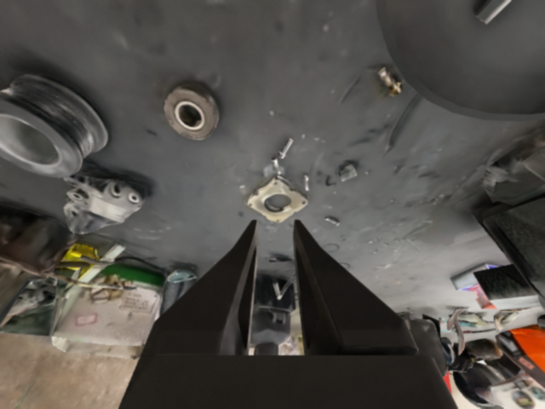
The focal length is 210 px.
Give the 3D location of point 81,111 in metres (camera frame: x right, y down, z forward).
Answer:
(-0.133, -0.065, 0.145)

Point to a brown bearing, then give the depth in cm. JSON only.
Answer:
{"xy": [201, 127], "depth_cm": 14.9}

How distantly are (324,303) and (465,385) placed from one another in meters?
1.157

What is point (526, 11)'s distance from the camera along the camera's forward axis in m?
0.070

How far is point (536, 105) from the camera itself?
3.10 inches

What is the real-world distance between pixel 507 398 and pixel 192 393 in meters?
0.993

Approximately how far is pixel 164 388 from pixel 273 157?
0.518 feet

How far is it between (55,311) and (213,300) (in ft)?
1.308

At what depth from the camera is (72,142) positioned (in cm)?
13.4

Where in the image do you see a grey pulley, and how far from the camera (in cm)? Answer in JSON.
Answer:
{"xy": [46, 112], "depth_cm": 12.6}

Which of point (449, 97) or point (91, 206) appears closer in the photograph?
point (449, 97)

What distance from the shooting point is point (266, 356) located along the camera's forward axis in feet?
0.156

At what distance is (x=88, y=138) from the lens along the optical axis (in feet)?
0.495

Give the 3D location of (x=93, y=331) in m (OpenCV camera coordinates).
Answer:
(-0.230, 0.162, 0.266)

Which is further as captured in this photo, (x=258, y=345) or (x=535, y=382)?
(x=535, y=382)

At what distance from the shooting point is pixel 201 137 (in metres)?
0.155

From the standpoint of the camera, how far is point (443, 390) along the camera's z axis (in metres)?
0.043

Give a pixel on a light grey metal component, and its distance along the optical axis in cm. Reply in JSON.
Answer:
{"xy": [94, 199], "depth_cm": 19.3}

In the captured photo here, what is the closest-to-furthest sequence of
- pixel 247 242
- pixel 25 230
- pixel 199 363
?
pixel 199 363
pixel 247 242
pixel 25 230

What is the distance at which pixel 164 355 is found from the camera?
0.048 meters
